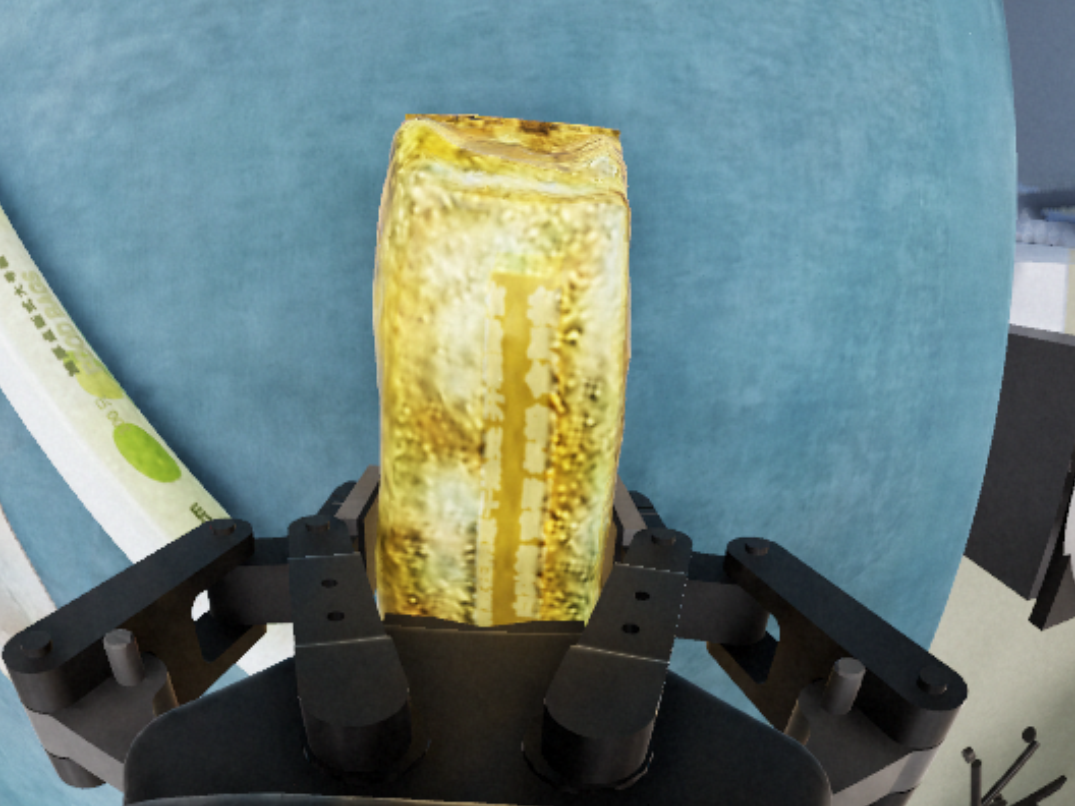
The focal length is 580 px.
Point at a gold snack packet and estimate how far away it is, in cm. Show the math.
Pixel: (461, 228)
Endpoints: (376, 370), (628, 370)
Size in pixels = 628 - 376 = 252 px
Actual size ≈ 5.1 cm
Distance = focal length × actual size / size in pixels = 580 × 5.1 / 252 = 11.7 cm
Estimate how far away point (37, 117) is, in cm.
17.2
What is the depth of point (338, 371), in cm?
18.5
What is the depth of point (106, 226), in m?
0.179
